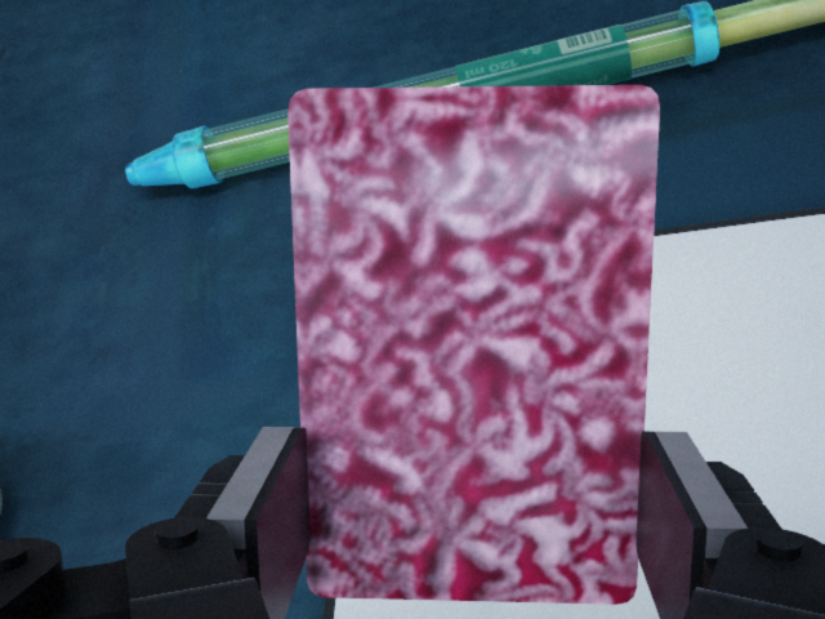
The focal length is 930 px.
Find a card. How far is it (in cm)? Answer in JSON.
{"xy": [496, 375], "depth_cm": 14.9}
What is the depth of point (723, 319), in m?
0.355
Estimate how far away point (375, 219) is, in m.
0.144
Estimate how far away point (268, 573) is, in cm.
12.5
